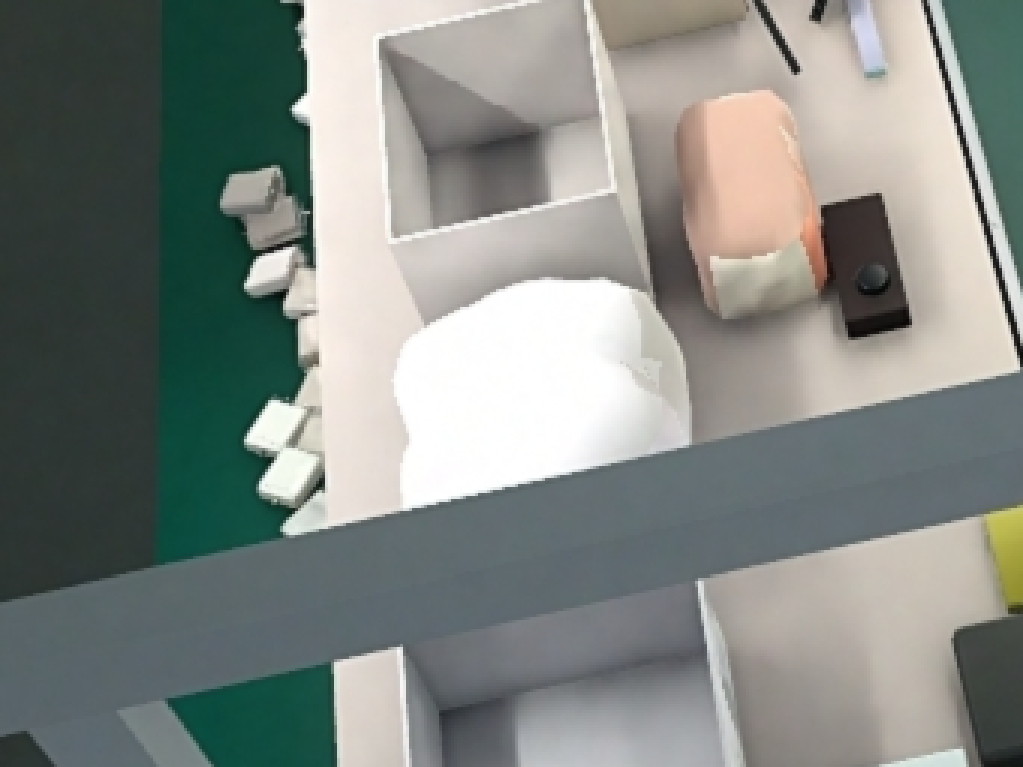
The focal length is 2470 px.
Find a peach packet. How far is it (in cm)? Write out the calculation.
Location: (744, 224)
Opposite edges: (683, 220), (812, 190)
Span in the image = √((812 - 683)² + (220 - 190)²) = 132 px
Real span ≈ 8.2 cm
Depth = focal length × real span / span in the image = 2470 × 8.2 / 132 = 153.4 cm
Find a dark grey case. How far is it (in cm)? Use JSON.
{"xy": [1015, 690], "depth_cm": 132.9}
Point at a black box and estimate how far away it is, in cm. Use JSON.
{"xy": [877, 278], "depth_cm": 151.0}
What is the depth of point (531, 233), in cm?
148.5
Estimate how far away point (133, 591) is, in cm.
78.5
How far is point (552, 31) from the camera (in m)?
1.60
